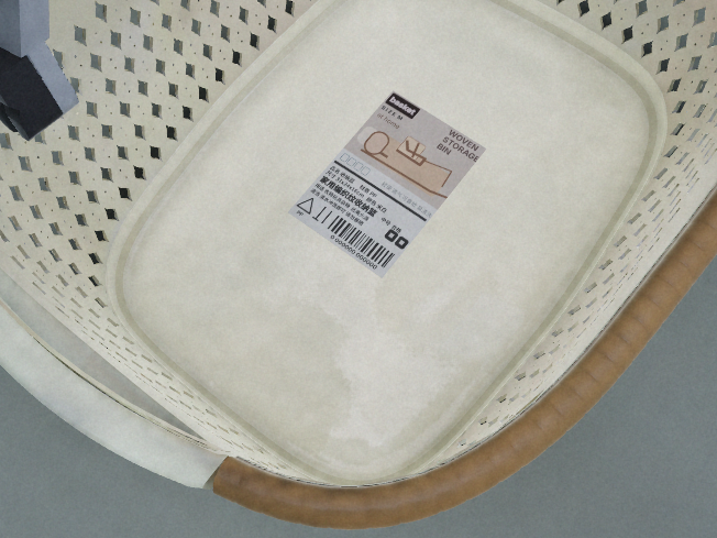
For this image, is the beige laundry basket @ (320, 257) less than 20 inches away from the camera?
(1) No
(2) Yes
2
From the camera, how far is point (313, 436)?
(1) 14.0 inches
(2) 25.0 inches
1
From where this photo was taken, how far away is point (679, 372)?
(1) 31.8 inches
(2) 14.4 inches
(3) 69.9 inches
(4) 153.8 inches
2
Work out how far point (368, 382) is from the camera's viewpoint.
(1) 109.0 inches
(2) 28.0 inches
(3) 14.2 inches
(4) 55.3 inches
3
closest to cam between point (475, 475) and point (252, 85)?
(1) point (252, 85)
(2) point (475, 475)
2
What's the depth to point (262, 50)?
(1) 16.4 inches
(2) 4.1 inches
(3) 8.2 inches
1
